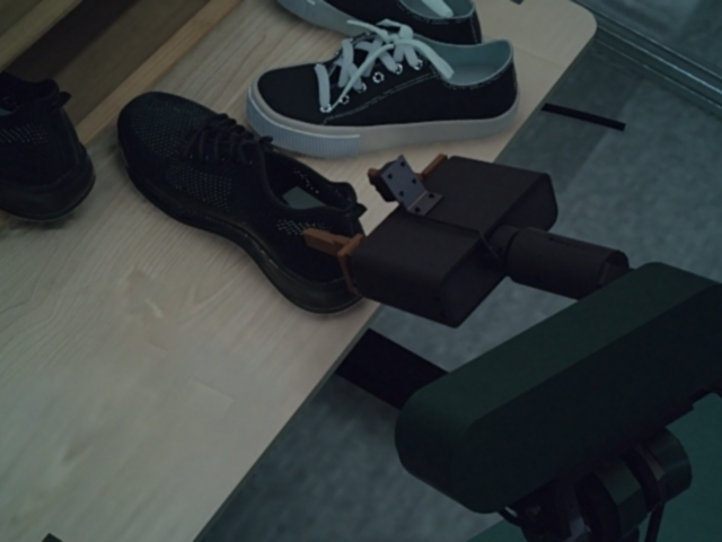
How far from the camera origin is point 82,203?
1508mm

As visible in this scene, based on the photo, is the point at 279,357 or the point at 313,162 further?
the point at 313,162

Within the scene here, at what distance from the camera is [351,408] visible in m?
2.339

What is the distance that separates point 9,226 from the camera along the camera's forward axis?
58.57 inches

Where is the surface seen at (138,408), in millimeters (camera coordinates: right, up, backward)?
(-176, -108, -1390)

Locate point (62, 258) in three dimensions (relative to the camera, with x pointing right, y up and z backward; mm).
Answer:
(-250, 11, -1472)

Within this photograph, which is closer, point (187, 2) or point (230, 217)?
point (230, 217)

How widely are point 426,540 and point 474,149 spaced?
790 mm

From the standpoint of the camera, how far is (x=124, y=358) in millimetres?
1417

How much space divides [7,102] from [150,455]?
0.351 m

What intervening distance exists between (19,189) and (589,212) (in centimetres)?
128.1

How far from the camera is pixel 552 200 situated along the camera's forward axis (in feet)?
4.362

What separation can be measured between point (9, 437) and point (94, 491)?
83 millimetres

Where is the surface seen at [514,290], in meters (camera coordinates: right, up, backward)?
(0.218, -0.028, -2.478)

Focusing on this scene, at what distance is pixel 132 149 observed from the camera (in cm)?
150.0

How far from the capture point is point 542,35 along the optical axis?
1674 millimetres

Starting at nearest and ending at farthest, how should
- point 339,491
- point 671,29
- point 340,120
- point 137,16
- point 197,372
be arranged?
point 197,372 < point 340,120 < point 137,16 < point 339,491 < point 671,29

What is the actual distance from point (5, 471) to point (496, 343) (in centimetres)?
117.0

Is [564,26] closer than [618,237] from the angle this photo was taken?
Yes

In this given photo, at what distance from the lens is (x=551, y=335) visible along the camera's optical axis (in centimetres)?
71.7

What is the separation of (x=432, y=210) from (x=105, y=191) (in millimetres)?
344

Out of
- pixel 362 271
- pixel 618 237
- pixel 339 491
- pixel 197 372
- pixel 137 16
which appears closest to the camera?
pixel 362 271

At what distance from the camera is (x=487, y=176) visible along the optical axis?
132.8 centimetres
